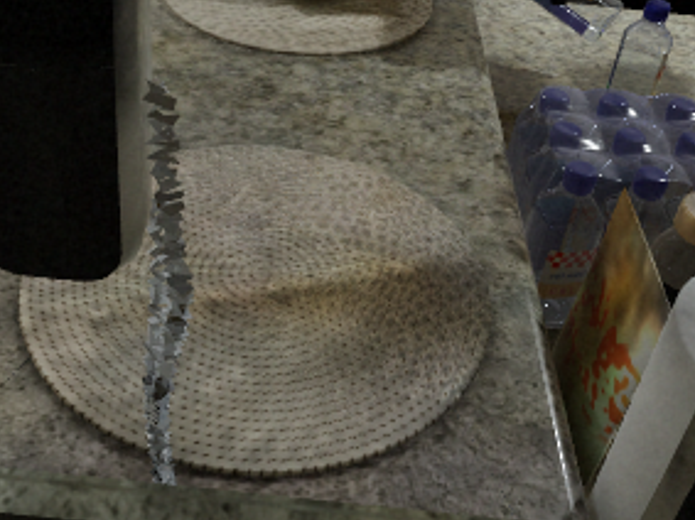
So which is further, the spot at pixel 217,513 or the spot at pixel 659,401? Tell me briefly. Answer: I'd go with the spot at pixel 659,401.
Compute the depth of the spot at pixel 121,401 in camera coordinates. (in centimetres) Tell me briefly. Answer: It's roughly 67.1 centimetres from the lens.
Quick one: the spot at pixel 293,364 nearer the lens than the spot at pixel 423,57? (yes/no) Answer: yes
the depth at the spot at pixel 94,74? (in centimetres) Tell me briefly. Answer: It's about 31.3 centimetres away.
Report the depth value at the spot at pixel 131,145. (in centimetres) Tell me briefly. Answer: About 34.2 centimetres from the camera.
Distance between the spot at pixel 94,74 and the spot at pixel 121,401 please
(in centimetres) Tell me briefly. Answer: They're about 40.1 centimetres apart.
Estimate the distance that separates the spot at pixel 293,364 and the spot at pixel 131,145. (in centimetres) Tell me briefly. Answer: Around 39.7 centimetres, point to point.
